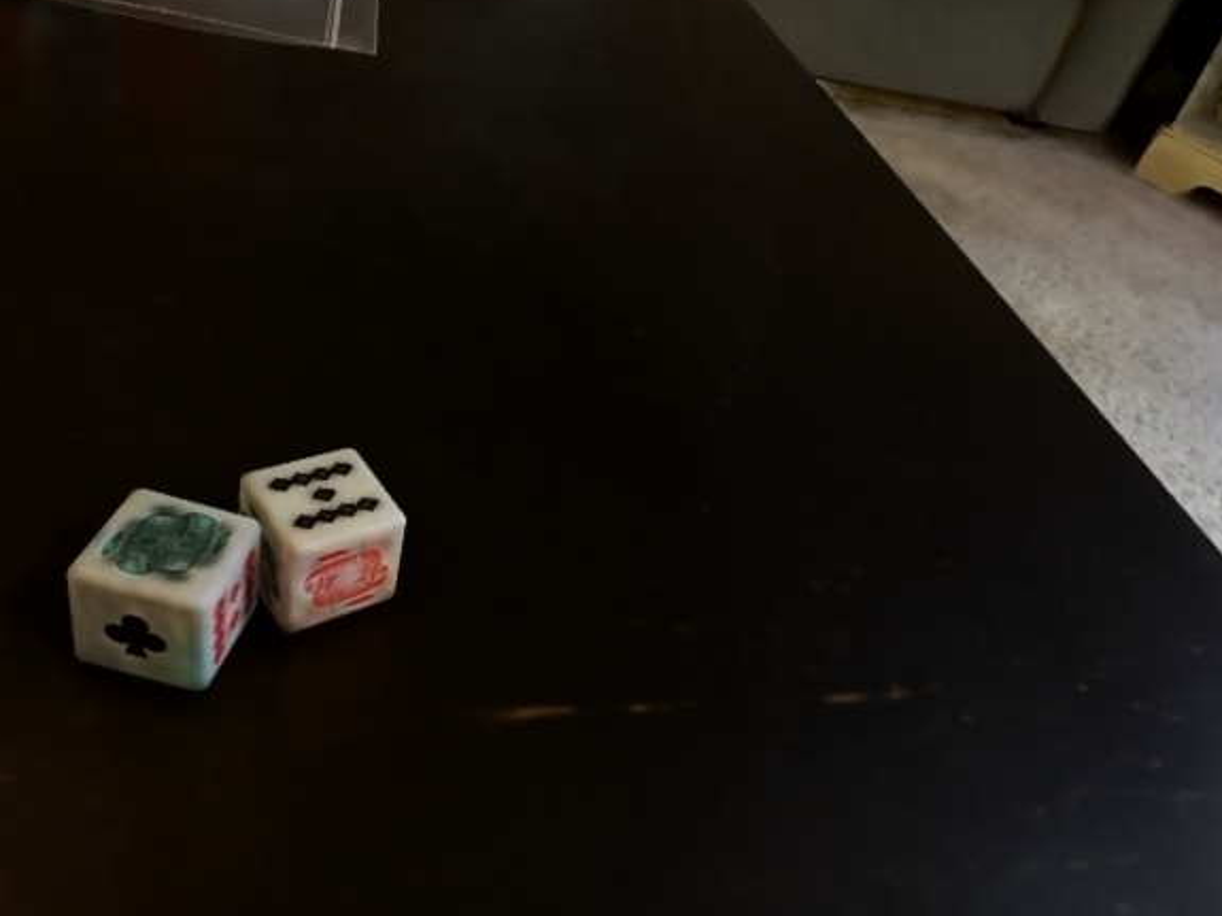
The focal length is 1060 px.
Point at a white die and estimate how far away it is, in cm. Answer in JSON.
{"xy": [147, 598], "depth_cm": 11.8}
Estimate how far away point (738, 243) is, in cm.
27.0
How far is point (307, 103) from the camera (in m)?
0.262
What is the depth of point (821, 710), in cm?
15.5
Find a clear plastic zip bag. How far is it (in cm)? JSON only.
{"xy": [317, 1], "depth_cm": 28.9}
